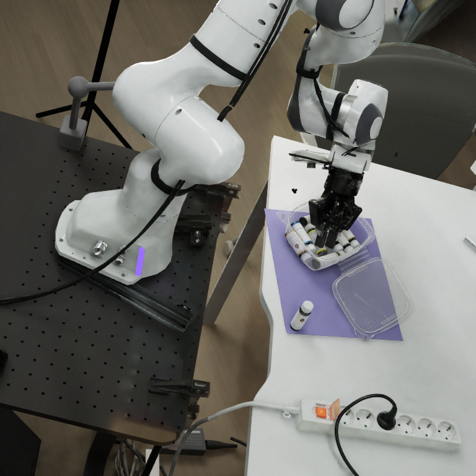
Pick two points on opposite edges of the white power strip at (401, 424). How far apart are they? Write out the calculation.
Actual size ≈ 6.0 cm
Edge pixels: (398, 444), (403, 413)
Size in pixels = √((403 - 398)² + (444 - 413)²) = 31 px
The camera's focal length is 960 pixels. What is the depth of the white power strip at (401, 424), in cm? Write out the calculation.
Distance = focal length × actual size / size in pixels = 960 × 6.0 / 31 = 185.8 cm
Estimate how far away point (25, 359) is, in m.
1.658
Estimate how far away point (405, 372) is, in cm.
193.7
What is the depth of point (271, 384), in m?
1.823
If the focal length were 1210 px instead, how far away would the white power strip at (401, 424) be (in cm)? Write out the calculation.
Distance = focal length × actual size / size in pixels = 1210 × 6.0 / 31 = 234.2 cm
